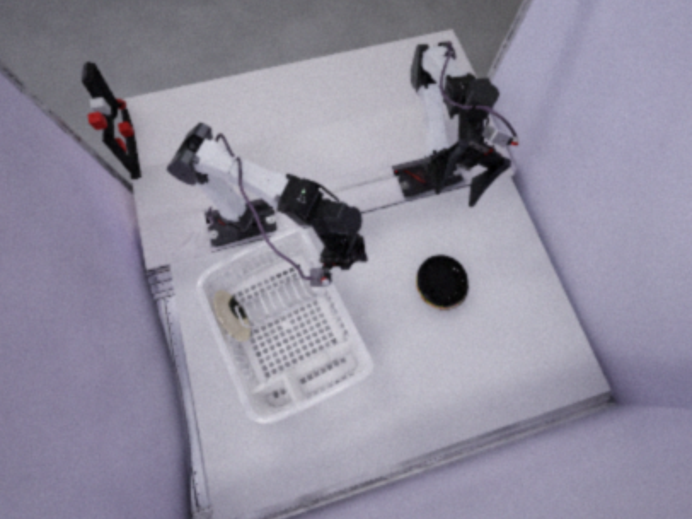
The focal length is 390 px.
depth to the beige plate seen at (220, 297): 105.0 cm
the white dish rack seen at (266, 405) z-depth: 101.8 cm
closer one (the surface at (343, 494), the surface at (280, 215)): the surface at (343, 494)
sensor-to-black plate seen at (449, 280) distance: 112.9 cm
